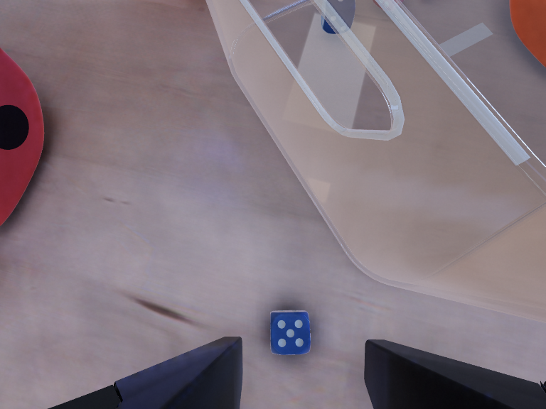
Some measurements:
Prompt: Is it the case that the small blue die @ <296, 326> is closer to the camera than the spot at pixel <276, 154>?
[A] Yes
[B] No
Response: [A]

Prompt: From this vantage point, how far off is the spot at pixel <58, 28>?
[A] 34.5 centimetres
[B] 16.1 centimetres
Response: [B]

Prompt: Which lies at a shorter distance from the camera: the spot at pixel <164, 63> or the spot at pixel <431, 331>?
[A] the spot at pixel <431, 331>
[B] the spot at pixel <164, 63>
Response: [A]

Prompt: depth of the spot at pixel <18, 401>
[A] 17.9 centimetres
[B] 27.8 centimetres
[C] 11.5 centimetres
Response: [C]

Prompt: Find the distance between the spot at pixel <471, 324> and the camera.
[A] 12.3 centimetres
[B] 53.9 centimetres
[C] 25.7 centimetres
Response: [A]

